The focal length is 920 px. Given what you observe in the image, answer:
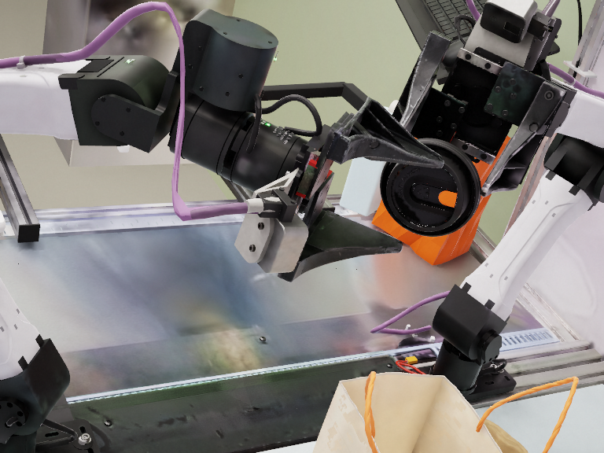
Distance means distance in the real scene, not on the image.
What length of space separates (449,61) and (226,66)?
0.80 metres

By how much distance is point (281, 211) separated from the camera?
65.2cm

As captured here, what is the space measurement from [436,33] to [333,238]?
0.735 ft

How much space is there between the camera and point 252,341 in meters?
1.28

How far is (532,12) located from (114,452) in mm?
656

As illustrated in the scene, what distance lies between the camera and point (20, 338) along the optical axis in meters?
0.90

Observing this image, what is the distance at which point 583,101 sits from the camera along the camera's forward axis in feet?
3.45

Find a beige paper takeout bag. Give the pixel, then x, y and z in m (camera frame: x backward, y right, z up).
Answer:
[392, 418], at (-0.882, 0.087, -0.185)

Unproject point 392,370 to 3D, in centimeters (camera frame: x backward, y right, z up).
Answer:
(-129.5, 12.8, -20.3)

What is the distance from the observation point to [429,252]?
1569 mm

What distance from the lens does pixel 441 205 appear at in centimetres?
80.4

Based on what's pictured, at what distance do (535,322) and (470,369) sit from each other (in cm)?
29.4

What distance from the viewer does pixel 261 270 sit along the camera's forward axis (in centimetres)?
143.7

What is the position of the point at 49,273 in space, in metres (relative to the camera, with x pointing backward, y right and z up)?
(-1.307, -0.360, -0.067)

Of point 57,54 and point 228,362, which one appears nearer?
point 57,54

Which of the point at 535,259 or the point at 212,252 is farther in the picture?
the point at 212,252

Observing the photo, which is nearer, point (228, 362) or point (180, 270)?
point (228, 362)

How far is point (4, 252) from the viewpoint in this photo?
132.5 centimetres
